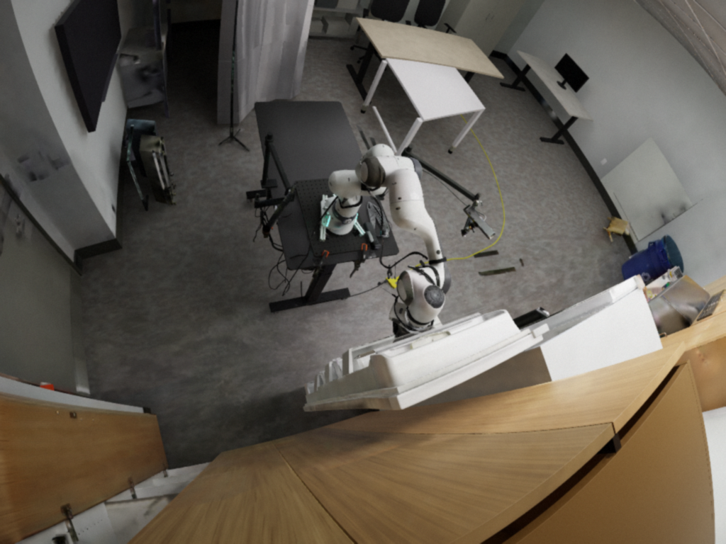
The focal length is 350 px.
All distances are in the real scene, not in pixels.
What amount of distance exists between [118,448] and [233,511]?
3.585 ft

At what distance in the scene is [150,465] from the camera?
144.8cm

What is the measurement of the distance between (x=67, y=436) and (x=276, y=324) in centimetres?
172.9

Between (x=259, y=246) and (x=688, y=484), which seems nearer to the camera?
(x=688, y=484)

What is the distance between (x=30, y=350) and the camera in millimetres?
1190

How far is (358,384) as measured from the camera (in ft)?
3.539

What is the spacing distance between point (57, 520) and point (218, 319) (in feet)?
6.094

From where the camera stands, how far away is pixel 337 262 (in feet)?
5.569

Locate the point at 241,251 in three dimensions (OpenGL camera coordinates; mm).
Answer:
(-942, 156, -2583)

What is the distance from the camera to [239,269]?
2.521m

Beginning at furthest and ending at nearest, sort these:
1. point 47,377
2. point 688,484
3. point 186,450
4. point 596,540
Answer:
point 186,450, point 47,377, point 688,484, point 596,540

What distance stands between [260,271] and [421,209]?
5.920 ft

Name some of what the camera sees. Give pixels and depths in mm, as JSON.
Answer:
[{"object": "wooden panel", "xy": [573, 402], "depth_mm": 537}, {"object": "fridge door", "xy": [417, 358], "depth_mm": 869}]

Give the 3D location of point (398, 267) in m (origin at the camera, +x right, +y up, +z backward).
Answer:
(0.298, 0.039, -2.942)

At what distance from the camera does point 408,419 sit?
1.240 m

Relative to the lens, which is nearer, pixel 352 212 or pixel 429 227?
pixel 429 227

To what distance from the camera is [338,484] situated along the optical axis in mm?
577

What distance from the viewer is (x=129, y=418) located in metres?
1.382
